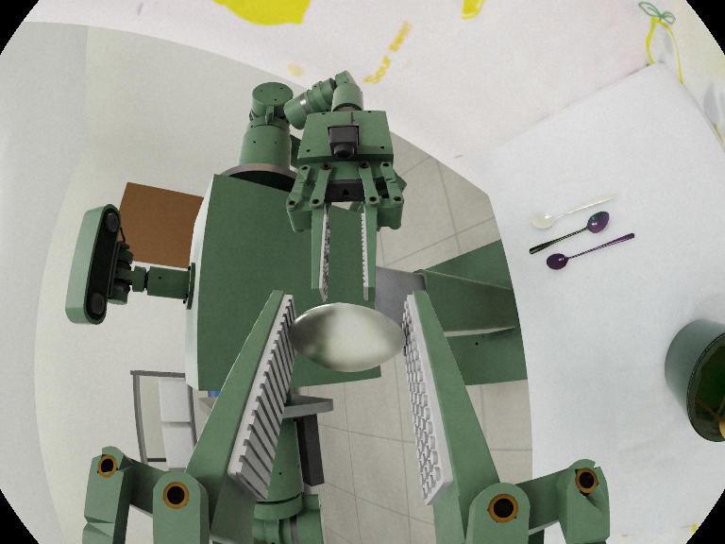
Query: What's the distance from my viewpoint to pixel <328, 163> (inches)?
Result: 9.9
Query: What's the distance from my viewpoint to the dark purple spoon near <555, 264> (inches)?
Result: 20.3
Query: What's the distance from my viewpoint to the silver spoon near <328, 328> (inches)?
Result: 3.3
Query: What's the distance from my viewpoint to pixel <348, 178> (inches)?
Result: 9.9
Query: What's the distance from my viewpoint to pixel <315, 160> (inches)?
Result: 10.3
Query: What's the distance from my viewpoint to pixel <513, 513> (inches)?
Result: 1.3
